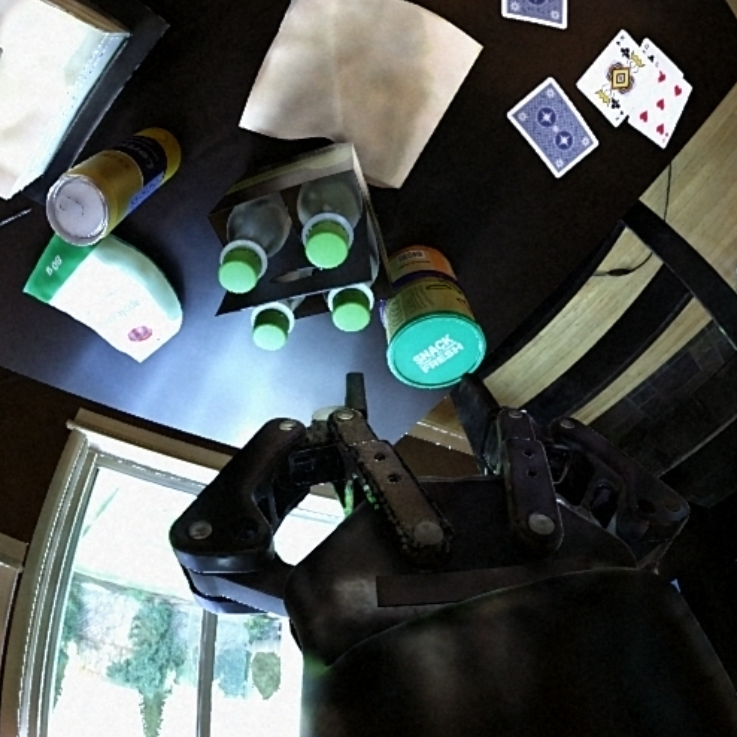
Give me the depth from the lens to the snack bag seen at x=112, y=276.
35.5 centimetres
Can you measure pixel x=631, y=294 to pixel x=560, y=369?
48.1 centimetres
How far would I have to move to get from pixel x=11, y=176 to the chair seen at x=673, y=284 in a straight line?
64.3 centimetres
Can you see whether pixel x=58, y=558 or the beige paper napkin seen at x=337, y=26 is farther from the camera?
pixel x=58, y=558
